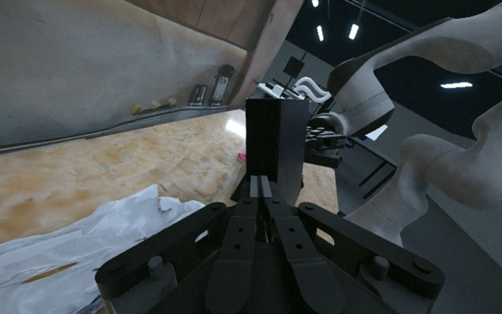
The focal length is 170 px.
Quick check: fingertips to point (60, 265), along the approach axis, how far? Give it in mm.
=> Around 35 millimetres forward.
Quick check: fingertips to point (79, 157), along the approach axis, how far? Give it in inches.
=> 9.1 inches ahead.
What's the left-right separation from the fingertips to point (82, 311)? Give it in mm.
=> Should be 198 millimetres left.
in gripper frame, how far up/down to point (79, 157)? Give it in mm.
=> Go 47 millimetres down.
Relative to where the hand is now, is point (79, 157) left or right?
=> Left!
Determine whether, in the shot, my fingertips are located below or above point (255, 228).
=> The fingertips appear above point (255, 228) in the shot.
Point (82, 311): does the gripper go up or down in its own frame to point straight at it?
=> In gripper coordinates, pointing straight at point (82, 311) requires the gripper to move down.
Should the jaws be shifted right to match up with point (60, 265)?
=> no
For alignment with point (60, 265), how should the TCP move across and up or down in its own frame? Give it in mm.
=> The gripper should go 242 millimetres left and 123 millimetres down.
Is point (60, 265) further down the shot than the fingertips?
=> Yes.
